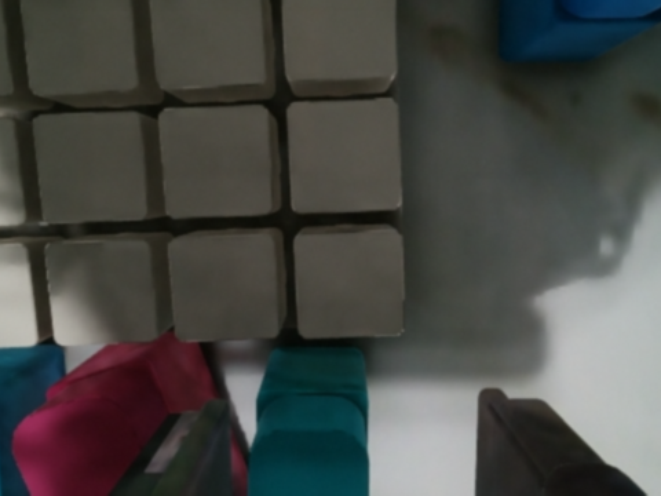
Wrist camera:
**Question:** What is the depth value of the point at column 101, row 22?
A: 61 mm
B: 122 mm
C: 30 mm
**Answer:** B

**Question:** Range to the point at column 511, row 47?
A: 104 mm
B: 49 mm
C: 71 mm
D: 151 mm
**Answer:** D

**Question:** the point at column 92, row 389 vs the point at column 182, row 398, which is further away
A: the point at column 182, row 398
B: the point at column 92, row 389
**Answer:** A

